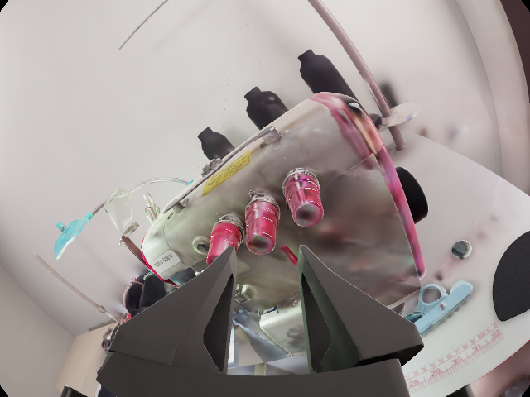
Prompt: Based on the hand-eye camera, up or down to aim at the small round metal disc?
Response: down

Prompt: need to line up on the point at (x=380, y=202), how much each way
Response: right by 9.2 centimeters, up by 0.1 centimeters

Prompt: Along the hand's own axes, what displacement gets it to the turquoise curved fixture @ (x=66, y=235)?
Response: left by 23.9 centimeters, down by 4.8 centimeters, forward by 5.8 centimeters

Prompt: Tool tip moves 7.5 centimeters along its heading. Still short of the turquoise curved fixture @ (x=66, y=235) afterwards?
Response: no

